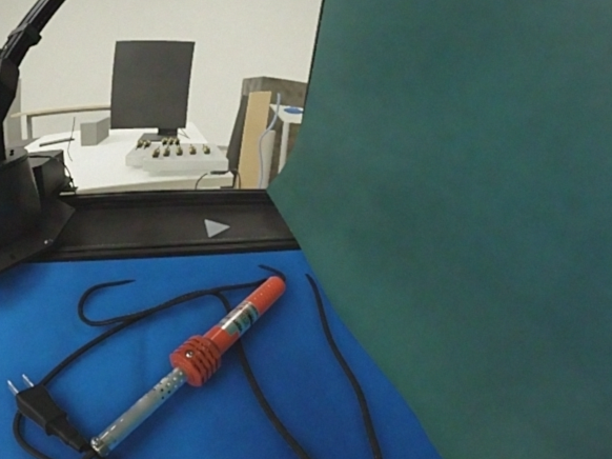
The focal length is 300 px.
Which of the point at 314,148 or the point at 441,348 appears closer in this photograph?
the point at 441,348

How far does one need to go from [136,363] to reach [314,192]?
0.255m

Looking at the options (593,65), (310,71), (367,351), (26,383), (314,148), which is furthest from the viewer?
(310,71)

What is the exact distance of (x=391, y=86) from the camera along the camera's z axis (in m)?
0.242

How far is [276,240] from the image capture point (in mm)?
317

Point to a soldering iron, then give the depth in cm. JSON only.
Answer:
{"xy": [197, 365], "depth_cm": 15.0}

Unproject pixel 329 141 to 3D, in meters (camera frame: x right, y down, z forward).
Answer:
(0.028, -0.103, 0.340)

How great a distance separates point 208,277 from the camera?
0.255 meters

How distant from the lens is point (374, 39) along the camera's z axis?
0.840ft

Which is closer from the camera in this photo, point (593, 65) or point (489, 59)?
point (593, 65)

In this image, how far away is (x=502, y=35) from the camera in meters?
0.135

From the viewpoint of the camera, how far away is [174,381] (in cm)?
14.1

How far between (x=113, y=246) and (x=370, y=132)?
27.0 centimetres

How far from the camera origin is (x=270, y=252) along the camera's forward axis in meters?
0.292

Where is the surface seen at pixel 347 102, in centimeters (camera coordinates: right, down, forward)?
(4.6, -14.0, 30.9)

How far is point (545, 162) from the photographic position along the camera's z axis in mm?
124

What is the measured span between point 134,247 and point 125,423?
0.597 feet

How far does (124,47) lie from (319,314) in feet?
3.493
